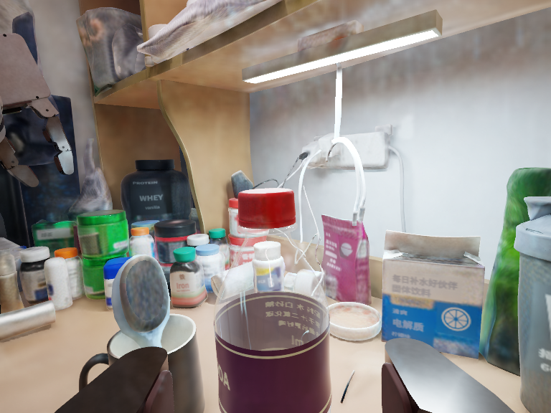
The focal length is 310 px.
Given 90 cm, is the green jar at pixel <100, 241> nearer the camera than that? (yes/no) Yes
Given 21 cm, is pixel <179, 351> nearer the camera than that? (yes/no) No
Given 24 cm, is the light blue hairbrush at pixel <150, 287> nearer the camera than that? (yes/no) No
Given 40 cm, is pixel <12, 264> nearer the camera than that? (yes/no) No
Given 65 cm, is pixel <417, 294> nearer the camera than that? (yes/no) Yes
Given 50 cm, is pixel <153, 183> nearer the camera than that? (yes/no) No
